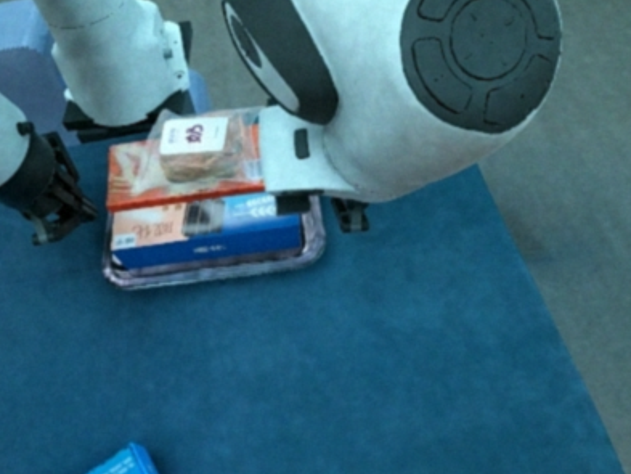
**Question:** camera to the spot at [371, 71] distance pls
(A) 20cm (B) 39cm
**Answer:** (A)

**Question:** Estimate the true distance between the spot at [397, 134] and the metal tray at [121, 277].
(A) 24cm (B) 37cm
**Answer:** (B)

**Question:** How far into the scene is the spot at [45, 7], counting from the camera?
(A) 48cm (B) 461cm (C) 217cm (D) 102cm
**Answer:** (A)

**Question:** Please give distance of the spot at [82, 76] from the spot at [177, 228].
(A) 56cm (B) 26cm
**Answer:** (B)

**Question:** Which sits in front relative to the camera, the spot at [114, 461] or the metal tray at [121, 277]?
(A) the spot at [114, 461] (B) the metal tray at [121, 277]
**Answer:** (A)

